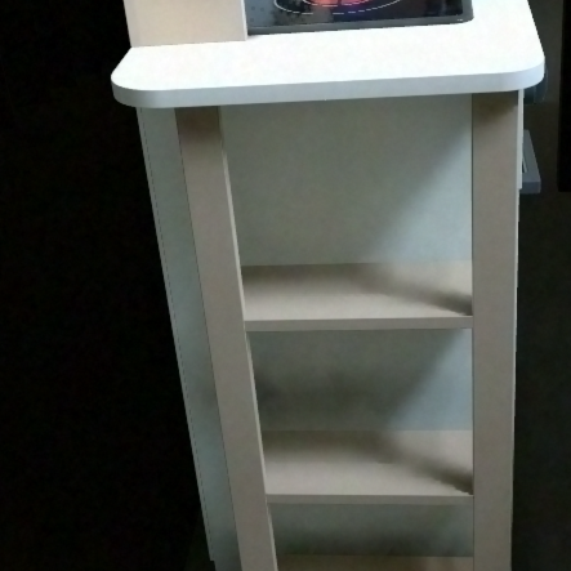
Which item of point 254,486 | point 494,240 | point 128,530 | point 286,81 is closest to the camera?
point 286,81

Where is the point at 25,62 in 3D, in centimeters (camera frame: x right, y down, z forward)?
(-57.1, -48.9, 231.7)

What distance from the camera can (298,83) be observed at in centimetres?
68.1

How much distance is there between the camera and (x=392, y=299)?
80.0 centimetres

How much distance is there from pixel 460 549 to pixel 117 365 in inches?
23.16

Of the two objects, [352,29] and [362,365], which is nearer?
[352,29]

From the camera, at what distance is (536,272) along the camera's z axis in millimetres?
1544

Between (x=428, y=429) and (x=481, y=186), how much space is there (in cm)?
28.7

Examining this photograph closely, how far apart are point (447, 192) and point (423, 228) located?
0.036 metres

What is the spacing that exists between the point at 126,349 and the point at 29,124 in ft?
3.232

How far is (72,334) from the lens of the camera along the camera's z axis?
4.906ft

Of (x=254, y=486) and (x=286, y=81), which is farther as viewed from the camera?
(x=254, y=486)

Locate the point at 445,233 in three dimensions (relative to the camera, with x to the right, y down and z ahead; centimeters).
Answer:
(12.5, -4.0, 83.3)

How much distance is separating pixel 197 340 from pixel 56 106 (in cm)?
157.3

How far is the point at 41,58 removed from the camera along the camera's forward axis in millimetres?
2328

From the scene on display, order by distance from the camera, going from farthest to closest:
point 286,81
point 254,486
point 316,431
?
point 316,431, point 254,486, point 286,81

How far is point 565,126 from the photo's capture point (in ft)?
5.604

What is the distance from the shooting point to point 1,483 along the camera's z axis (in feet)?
4.005

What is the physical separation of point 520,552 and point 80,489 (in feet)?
1.594

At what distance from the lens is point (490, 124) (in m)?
0.695

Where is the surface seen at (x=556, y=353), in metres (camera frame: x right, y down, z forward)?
(0.345, 0.087, 1.362)

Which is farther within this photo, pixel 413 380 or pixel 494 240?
pixel 413 380

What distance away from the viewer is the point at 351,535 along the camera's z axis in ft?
3.286
